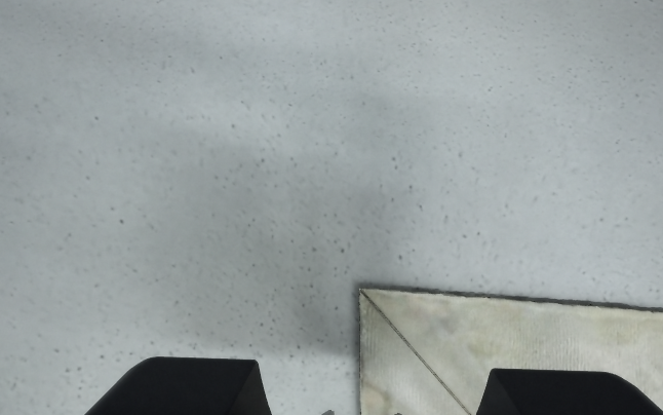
> camera to the spot at x=388, y=33 distance pls
No need to be exact.
Approx. 19 cm.
> In the actual world, the spot at x=61, y=197 is how far from the spot at x=388, y=33? No need to be exact.
Approx. 23 cm.
> If I'm looking through this camera, how far away is the spot at x=432, y=327? No need to be exact.
Approx. 17 cm.
> From this vantage point, how far off is the spot at x=47, y=103? No need to be exact.
Approx. 20 cm.
> How far is the spot at x=185, y=172 from where the picture was taken? No need to be exact.
Approx. 19 cm.
